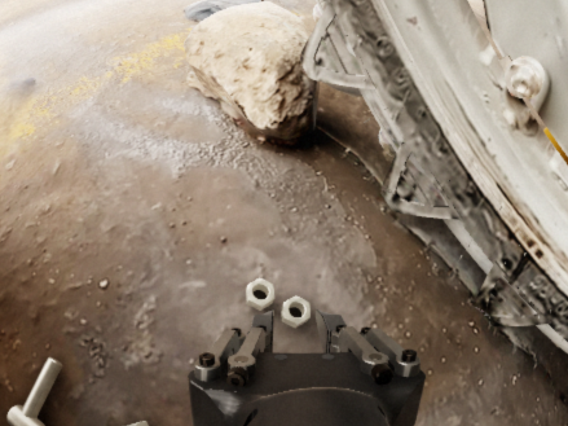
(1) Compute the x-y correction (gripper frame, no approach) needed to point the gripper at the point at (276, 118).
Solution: left by 1.4 centimetres; up by 16.0 centimetres
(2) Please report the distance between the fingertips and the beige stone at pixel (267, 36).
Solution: around 26.6 centimetres
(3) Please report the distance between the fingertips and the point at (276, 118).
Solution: around 18.1 centimetres
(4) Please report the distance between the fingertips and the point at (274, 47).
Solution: around 25.1 centimetres
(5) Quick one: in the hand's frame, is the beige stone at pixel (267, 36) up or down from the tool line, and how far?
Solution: up by 25.1 centimetres
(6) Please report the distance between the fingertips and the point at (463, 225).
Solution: around 15.2 centimetres
